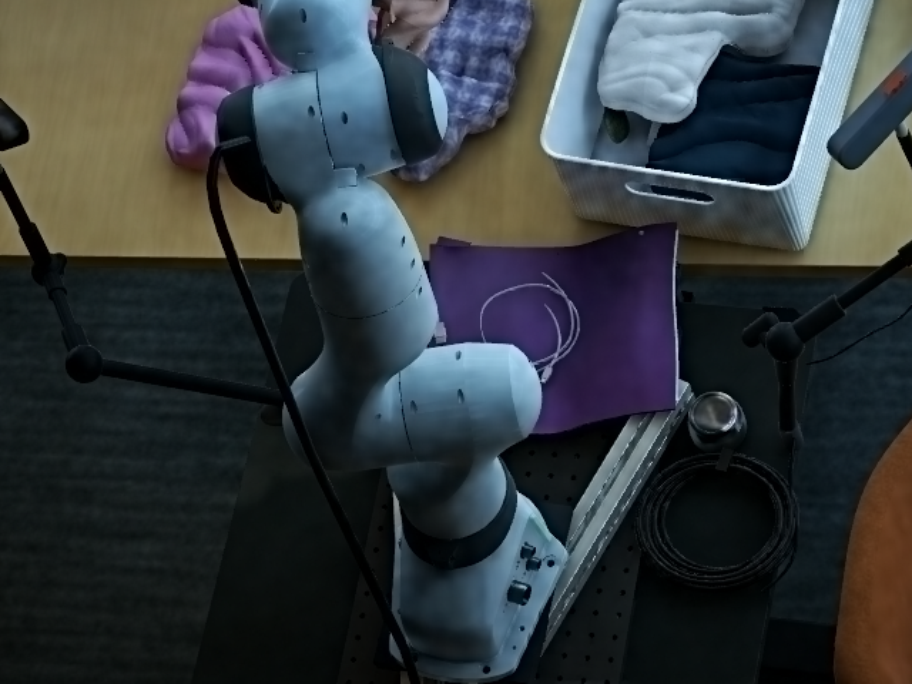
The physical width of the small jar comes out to 0.06m.
